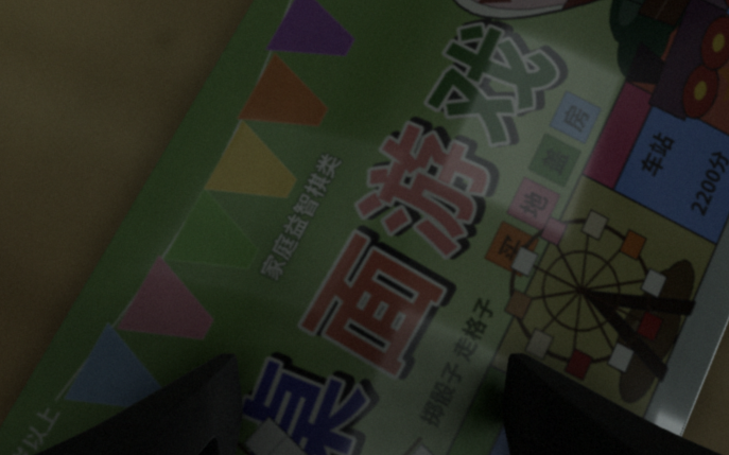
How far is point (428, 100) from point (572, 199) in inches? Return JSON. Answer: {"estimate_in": 1.4}
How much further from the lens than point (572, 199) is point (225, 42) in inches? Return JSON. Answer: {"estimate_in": 1.3}
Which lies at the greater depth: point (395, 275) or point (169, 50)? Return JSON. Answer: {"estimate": "point (169, 50)"}
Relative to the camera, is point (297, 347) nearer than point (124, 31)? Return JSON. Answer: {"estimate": true}
